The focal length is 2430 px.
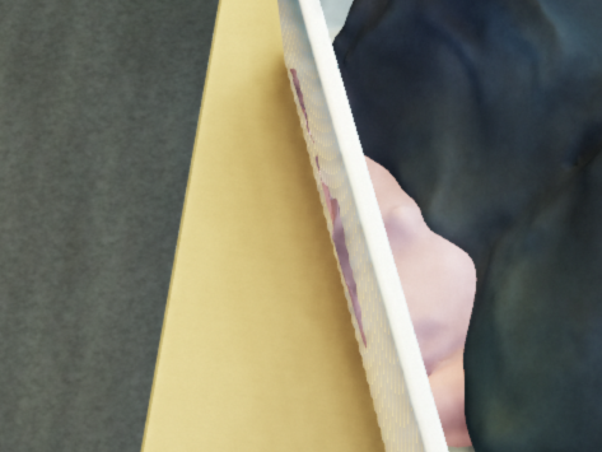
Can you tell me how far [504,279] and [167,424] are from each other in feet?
0.469

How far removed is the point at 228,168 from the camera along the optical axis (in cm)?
96.8

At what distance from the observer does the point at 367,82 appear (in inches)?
36.42

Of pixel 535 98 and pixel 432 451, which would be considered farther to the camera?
pixel 535 98

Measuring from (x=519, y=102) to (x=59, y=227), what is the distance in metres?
1.030

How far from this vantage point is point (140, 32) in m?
1.969

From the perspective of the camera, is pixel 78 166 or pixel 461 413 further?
pixel 78 166

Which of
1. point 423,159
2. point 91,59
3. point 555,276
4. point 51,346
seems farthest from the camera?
point 91,59

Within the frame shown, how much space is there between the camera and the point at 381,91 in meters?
0.921

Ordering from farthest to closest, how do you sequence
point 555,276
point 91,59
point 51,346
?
point 91,59 → point 51,346 → point 555,276

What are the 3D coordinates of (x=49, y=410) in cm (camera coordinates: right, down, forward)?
(-18.2, 13.4, 176.2)

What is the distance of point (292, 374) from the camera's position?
91.2cm

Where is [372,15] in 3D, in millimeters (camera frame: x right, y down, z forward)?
(27, -80, 924)

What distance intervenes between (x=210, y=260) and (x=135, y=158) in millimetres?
959

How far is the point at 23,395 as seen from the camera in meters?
1.770

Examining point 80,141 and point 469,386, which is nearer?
point 469,386

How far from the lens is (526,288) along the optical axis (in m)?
0.840

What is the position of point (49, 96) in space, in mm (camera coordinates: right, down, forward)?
(-200, -103, 1931)

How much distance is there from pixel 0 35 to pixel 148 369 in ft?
1.134

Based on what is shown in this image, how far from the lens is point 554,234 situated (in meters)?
0.839

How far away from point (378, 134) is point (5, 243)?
961mm

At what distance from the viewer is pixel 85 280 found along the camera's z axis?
5.997 feet

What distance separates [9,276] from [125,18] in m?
0.265
